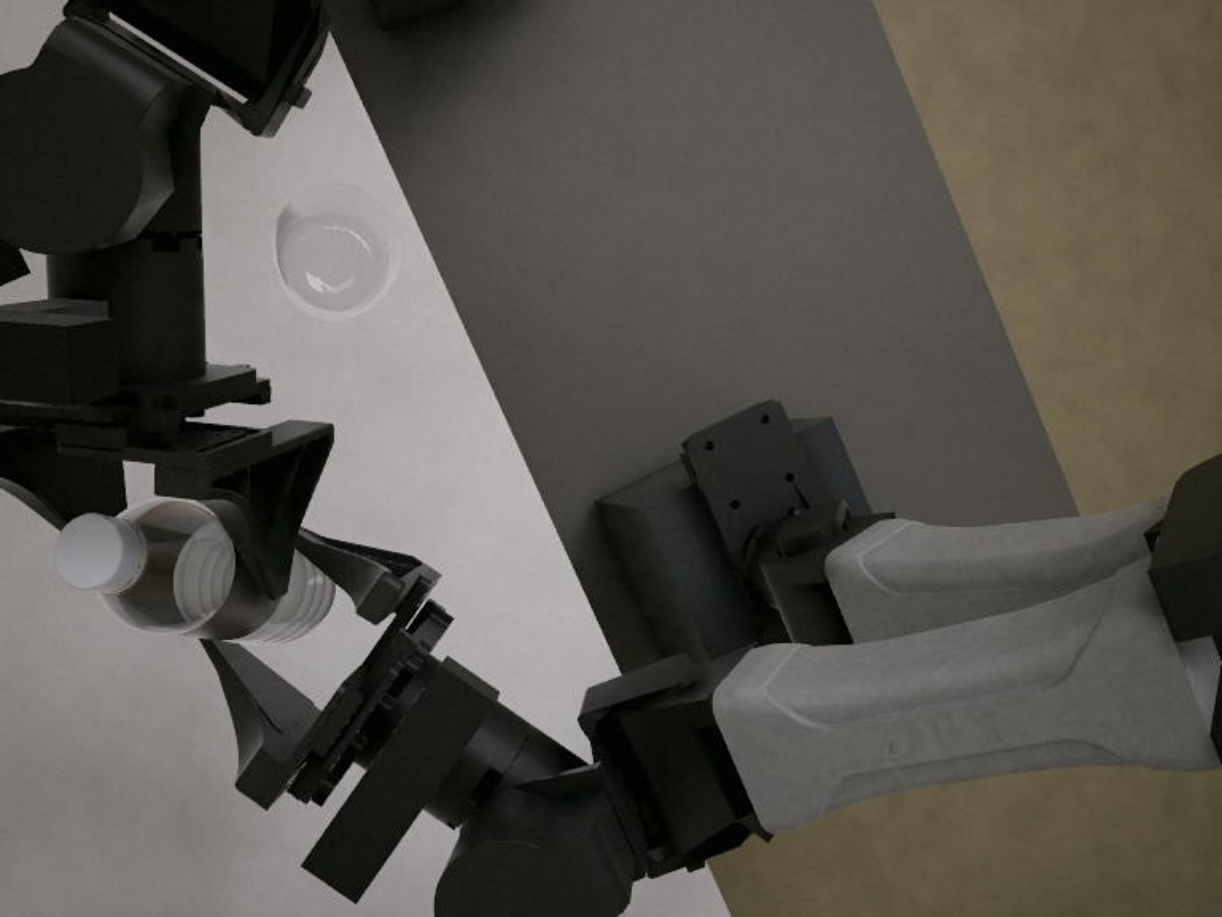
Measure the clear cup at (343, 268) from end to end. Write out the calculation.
True size ≈ 7.3 cm
Opposite edges: (316, 185), (359, 314)
Apparent size = √((359 - 316)² + (314 - 185)²) = 136 px
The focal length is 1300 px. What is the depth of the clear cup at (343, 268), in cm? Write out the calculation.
Depth = focal length · true size / apparent size = 1300 · 7.3 / 136 = 69.8 cm
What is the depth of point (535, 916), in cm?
48.7
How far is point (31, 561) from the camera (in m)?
0.725
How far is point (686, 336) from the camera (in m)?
0.959
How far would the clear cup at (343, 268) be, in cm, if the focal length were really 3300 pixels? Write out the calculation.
Depth = focal length · true size / apparent size = 3300 · 7.3 / 136 = 177.1 cm
